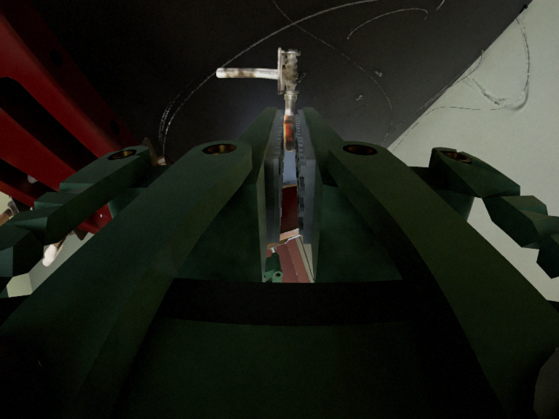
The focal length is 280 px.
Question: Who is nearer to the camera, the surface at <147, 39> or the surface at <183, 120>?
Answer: That's the surface at <147, 39>.

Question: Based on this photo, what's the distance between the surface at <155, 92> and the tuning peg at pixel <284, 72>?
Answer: About 101 mm apart.

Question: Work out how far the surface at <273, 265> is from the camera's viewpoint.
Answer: That's 314 mm.

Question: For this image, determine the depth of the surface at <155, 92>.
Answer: Roughly 162 mm from the viewpoint.

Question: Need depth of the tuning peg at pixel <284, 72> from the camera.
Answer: 111 mm from the camera.

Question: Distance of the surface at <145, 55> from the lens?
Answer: 128 mm from the camera.

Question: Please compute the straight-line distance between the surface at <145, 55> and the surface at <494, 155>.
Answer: roughly 358 mm

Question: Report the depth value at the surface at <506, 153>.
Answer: It's about 241 mm away.

